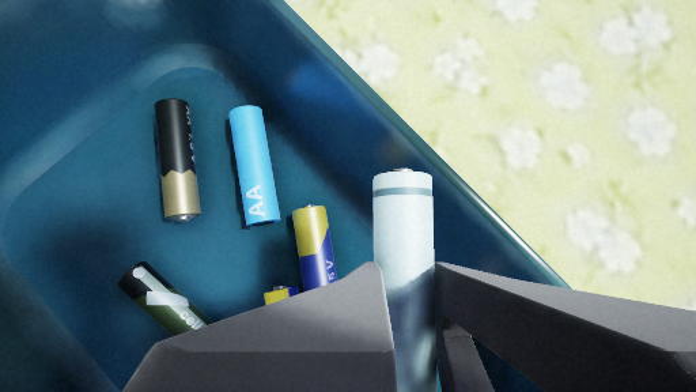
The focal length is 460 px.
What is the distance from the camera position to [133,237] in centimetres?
19.1

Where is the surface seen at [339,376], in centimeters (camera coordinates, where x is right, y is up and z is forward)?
(-0.1, -1.2, 3.0)

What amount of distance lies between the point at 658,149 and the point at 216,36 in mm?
202

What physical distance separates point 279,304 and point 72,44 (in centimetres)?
17.2

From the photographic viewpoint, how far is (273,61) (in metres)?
0.176

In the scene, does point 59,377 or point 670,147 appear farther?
point 670,147

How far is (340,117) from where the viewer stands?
0.166 meters

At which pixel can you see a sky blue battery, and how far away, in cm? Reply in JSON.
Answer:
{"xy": [252, 168], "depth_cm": 18.4}

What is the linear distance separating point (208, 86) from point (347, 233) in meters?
0.090

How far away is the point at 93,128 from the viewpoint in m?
0.199

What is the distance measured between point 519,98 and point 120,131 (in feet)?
0.587

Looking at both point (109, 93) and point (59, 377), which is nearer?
point (59, 377)

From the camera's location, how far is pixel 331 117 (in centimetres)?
17.1

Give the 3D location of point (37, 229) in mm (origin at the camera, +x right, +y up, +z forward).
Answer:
(-130, -14, 191)

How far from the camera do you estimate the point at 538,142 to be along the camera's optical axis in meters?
0.205

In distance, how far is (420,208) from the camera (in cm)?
10.1

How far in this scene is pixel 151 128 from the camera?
199 millimetres
